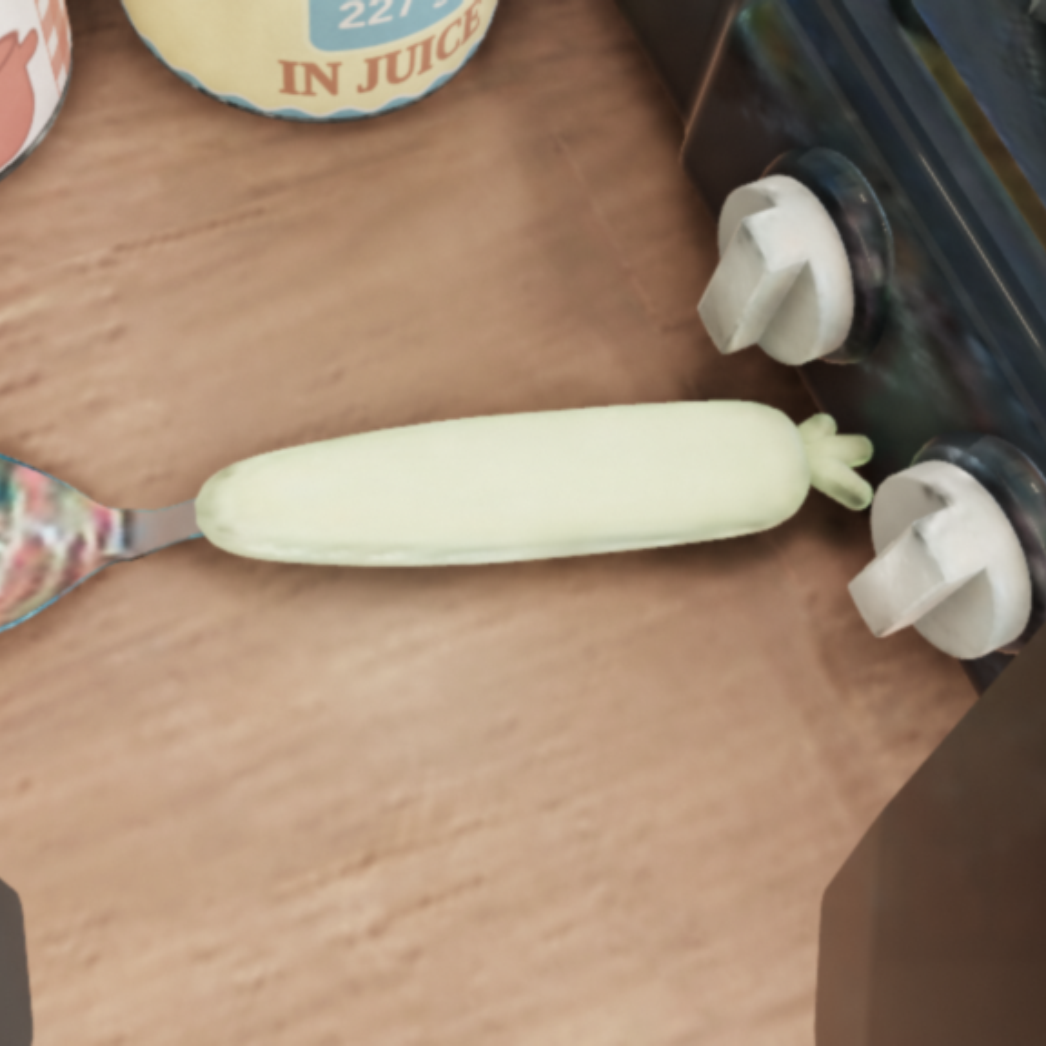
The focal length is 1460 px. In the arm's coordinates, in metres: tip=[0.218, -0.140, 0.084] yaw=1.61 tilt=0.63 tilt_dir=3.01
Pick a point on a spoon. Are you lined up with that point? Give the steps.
Spoon: at (582, 471)
Going straight down, the gripper lands at: (380, 1028)
Offset right in the image ~ 0.025 m
Offset up in the image ~ 0.073 m
Image right, in the arm's axes = (cos(yaw), sin(yaw)) = (cos(1.61), sin(1.61)) = (-0.039, 0.999)
Image up, in the arm's axes = (-sin(yaw), cos(yaw)) = (-0.999, -0.039)
Move = offset right * image right + offset up * image up = 0.025 * (-0.039, 0.999) + 0.073 * (-0.999, -0.039) = (-0.074, 0.022) m
Goal = tip + move = (0.218, -0.140) + (-0.074, 0.022) = (0.144, -0.118) m
Length of the move = sqrt((-0.074)**2 + 0.022**2) = 0.077 m
Lined up (within 0.02 m)? 0.077 >= 0.02, so no
